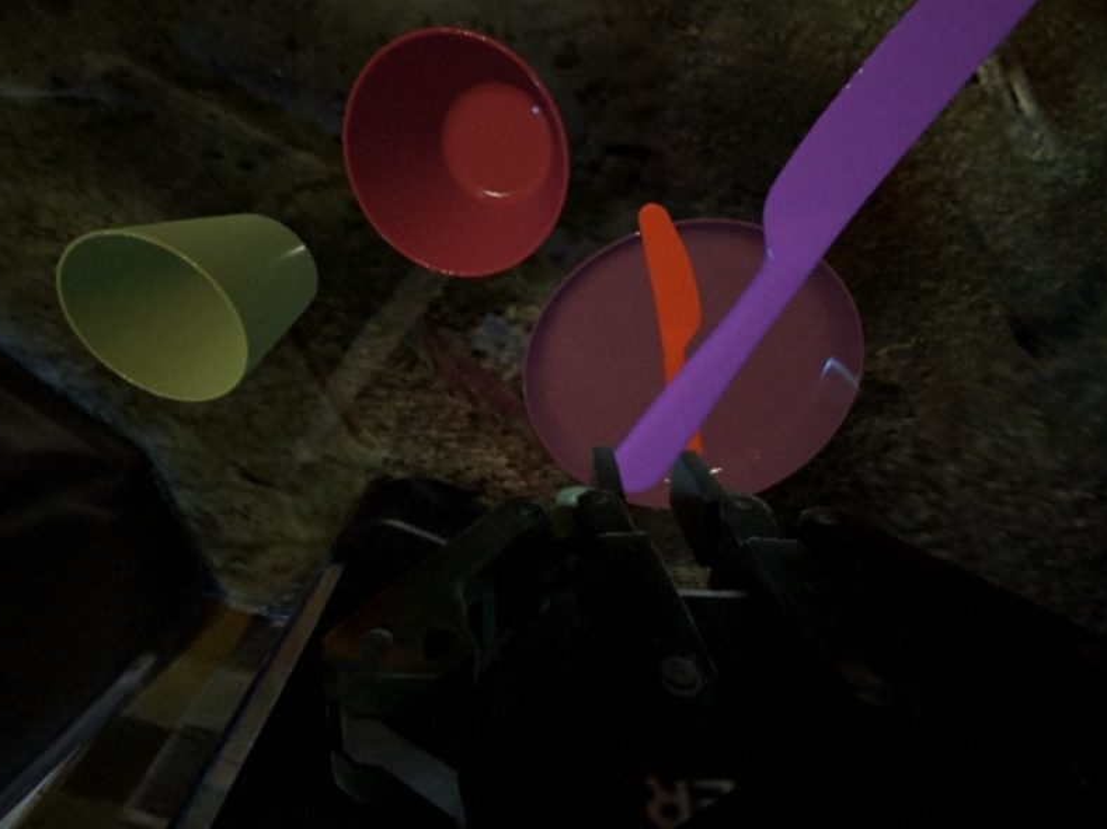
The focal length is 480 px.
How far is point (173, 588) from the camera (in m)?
0.381
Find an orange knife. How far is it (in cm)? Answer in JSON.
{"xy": [669, 250], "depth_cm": 23.2}
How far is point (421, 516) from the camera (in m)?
0.332
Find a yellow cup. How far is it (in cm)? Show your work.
Position in the image: (133, 300)
Endpoints: (180, 220), (201, 400)
Size in pixels = sqrt((201 - 180)**2 + (400 - 220)**2) = 181 px
Actual size ~ 7.9 cm
Depth = focal length * actual size / size in pixels = 480 * 7.9 / 181 = 21.0 cm
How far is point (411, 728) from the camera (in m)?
0.071
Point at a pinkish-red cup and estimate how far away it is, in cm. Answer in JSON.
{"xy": [458, 126], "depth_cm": 23.1}
